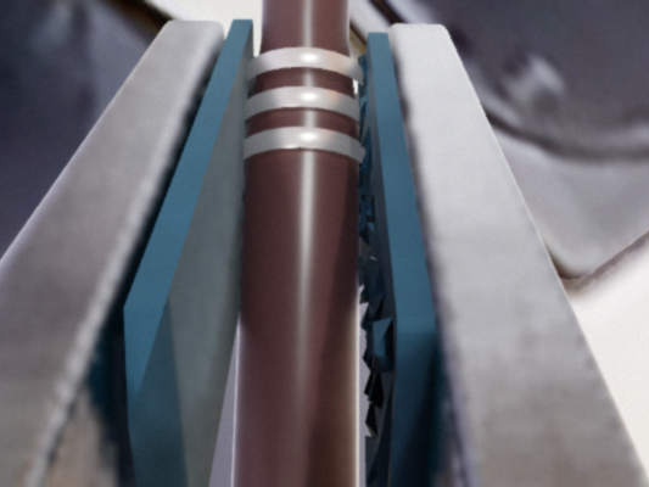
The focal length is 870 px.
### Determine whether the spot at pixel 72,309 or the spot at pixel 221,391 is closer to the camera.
That would be the spot at pixel 72,309.

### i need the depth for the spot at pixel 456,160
Depth: 60 mm.

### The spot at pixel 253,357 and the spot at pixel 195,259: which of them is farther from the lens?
Looks like the spot at pixel 253,357.

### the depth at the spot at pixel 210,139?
62 mm or so.

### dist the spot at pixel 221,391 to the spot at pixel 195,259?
About 16 mm apart.

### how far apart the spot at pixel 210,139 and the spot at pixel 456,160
Best guess: 17 mm.

